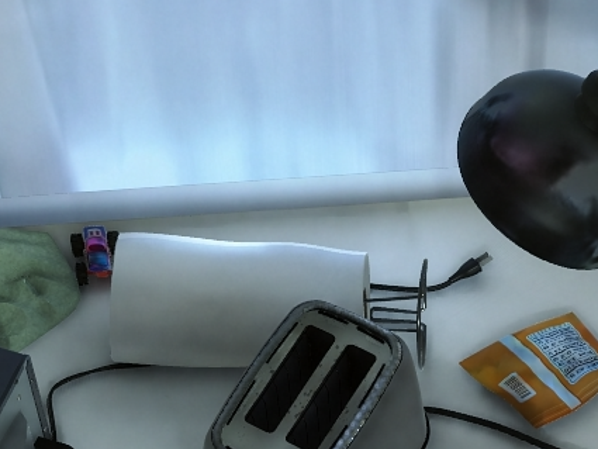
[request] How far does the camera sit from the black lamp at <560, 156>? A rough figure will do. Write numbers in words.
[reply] two hundred thirty-six centimetres
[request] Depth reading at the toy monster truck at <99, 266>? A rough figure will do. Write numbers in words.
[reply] three hundred centimetres
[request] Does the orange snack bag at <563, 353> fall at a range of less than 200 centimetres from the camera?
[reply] no
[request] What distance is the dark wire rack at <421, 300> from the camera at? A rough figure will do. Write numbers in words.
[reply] two hundred eighty-seven centimetres
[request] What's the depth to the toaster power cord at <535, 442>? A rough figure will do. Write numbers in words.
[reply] two hundred eighty-eight centimetres
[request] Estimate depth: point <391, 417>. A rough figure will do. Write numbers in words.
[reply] two hundred seventy-six centimetres
